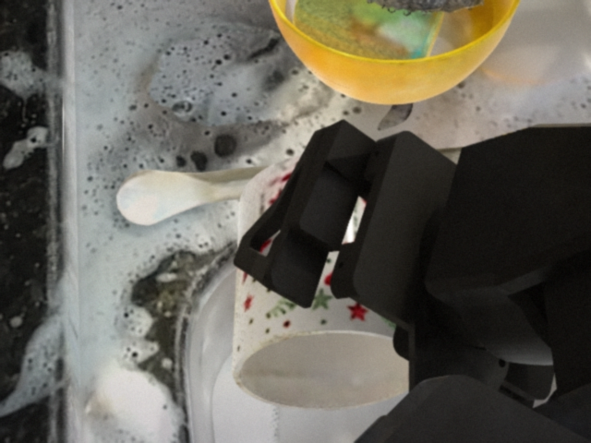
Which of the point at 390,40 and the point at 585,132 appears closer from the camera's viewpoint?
the point at 585,132

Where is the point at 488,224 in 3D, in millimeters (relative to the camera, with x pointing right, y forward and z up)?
(59, 281, -1)

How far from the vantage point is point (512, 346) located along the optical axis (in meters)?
0.293

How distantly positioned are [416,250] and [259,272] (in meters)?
0.060

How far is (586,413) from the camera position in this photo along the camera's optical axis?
197 millimetres

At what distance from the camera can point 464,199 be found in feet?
0.974

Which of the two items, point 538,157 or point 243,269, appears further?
point 243,269

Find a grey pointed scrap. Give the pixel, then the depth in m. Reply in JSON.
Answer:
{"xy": [401, 116], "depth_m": 0.533}

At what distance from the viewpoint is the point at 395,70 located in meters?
0.460

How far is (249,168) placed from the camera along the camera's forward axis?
1.695ft

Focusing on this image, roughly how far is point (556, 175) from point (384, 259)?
0.069 m

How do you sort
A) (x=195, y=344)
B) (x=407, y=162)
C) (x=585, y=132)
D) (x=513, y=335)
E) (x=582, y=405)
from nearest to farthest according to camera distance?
1. (x=582, y=405)
2. (x=585, y=132)
3. (x=513, y=335)
4. (x=407, y=162)
5. (x=195, y=344)

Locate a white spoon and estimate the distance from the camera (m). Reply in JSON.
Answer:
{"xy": [137, 201], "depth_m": 0.505}

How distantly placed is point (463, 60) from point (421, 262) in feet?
0.595

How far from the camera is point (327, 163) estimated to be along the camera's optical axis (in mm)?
329

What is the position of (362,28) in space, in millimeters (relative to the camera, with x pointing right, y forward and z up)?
(35, 475, 100)

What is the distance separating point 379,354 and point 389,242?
119 millimetres

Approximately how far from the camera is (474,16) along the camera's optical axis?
51.6 centimetres

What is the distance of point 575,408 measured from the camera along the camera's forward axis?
205mm
